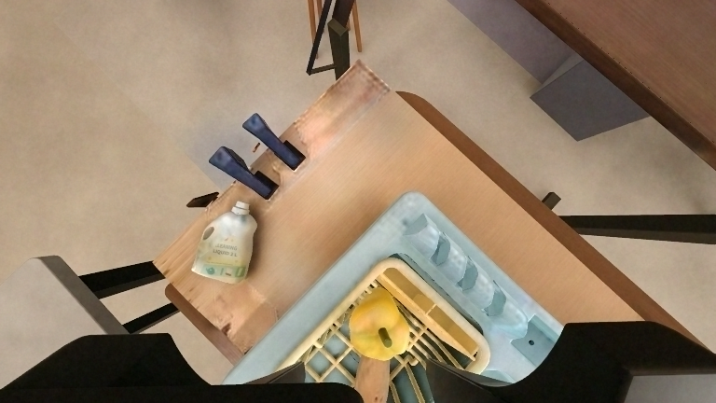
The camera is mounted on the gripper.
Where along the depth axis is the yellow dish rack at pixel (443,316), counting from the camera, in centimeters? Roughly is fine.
Roughly 24 centimeters from the viewpoint.
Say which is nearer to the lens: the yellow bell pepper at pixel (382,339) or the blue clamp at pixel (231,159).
Closer: the yellow bell pepper
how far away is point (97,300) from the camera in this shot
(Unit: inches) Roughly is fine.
About 13 inches.
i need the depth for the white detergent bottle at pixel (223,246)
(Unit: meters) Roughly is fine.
The camera is 0.26 meters from the white detergent bottle at pixel (223,246).
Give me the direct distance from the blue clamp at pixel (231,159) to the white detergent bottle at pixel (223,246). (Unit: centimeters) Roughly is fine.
roughly 10 centimeters
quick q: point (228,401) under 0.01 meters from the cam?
nope
